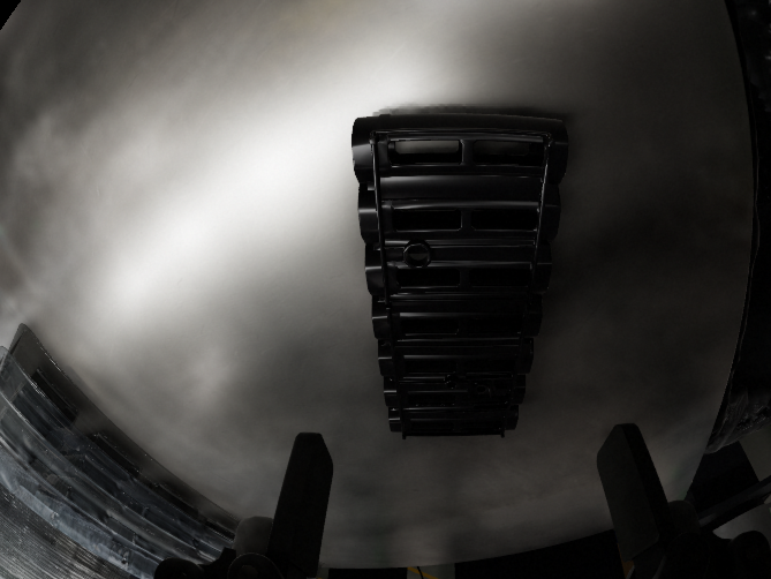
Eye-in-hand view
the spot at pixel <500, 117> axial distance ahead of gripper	0.04 m
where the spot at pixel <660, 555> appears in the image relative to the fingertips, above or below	below
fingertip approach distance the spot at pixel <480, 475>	0.06 m
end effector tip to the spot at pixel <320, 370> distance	0.10 m
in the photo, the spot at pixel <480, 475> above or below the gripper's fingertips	below
